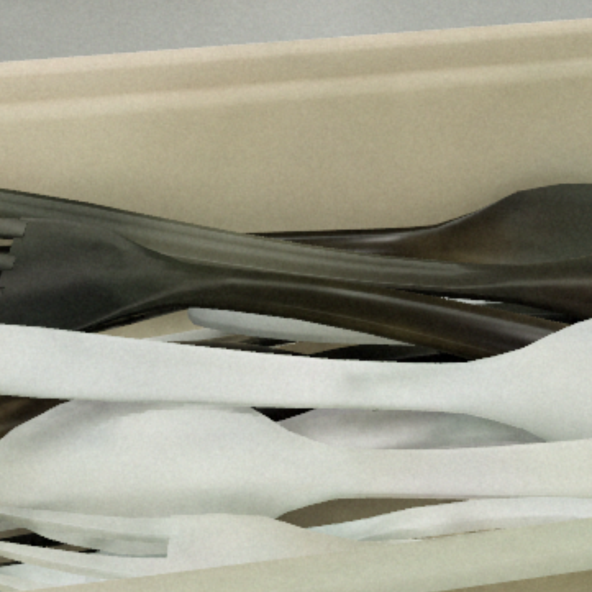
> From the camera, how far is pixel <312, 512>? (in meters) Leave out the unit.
0.21
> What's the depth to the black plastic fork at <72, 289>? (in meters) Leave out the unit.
0.22
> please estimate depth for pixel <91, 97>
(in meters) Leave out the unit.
0.25
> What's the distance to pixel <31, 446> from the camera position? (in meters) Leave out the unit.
0.19
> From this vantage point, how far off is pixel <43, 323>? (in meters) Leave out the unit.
0.21
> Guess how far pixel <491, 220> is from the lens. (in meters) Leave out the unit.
0.25
